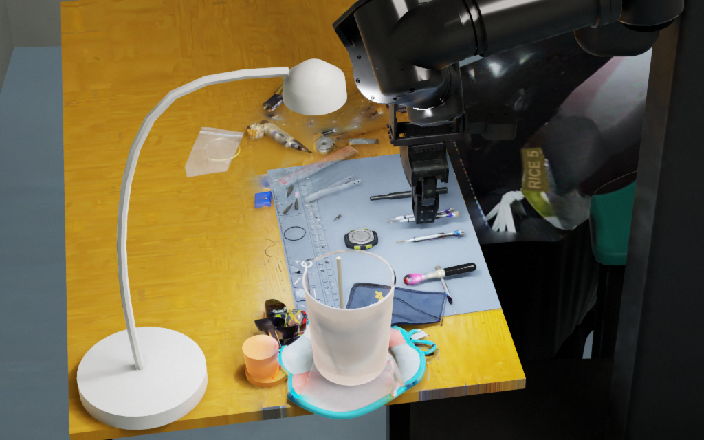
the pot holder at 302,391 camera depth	6.8 ft
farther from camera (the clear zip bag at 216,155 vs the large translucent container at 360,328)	The clear zip bag
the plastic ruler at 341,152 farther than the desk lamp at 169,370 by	1.4 ft
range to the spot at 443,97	6.7 ft
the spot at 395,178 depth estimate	8.0 ft
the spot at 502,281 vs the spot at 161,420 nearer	The spot at 161,420
